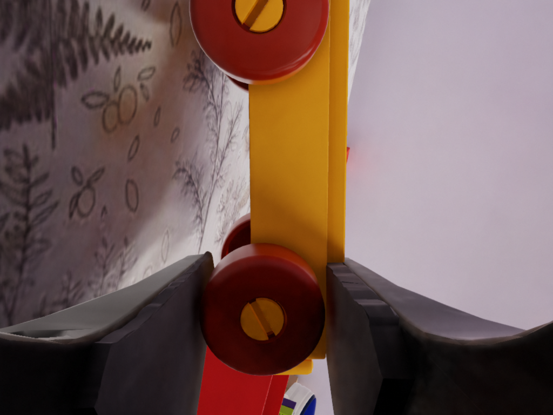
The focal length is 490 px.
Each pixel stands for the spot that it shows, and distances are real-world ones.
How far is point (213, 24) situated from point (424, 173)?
41.3cm

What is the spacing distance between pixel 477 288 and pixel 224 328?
0.452m

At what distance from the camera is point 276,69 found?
9.6 centimetres

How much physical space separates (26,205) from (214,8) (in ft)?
0.168

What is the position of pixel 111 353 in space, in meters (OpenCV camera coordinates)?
(-0.019, 0.017, 0.058)

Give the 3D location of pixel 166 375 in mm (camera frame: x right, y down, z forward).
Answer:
(-19, 29, 84)

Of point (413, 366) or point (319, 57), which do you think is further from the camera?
point (319, 57)

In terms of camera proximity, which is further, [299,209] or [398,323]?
[299,209]

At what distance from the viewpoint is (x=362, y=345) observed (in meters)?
0.077

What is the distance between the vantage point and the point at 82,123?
0.334 ft

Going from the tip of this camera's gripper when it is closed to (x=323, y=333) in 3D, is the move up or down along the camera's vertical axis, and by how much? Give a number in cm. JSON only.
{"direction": "down", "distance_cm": 1.9}

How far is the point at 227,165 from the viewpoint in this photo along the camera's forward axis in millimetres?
190

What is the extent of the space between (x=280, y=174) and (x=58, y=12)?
0.178 feet

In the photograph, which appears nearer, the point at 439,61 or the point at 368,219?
the point at 439,61

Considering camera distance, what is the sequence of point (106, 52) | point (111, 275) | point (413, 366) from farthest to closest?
1. point (111, 275)
2. point (106, 52)
3. point (413, 366)

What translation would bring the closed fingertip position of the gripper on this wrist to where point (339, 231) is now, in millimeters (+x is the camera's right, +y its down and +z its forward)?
(18, -5, -10)

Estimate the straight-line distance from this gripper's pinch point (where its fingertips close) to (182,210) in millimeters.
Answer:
44

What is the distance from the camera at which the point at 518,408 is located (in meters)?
0.038

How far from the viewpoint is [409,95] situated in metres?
0.458

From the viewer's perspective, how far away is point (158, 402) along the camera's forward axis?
0.079 m

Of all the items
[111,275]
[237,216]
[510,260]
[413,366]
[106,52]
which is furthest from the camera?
[510,260]

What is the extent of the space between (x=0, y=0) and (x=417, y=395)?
0.273 feet

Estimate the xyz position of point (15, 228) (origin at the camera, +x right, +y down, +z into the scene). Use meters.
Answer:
(-0.048, 0.004, 0.092)

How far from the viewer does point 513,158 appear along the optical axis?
1.470 feet

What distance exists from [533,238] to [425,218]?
10.0 centimetres

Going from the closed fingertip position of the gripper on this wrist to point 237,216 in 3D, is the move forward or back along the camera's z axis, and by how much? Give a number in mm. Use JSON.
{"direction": "forward", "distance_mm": 92}

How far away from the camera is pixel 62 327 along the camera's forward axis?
6.4 centimetres
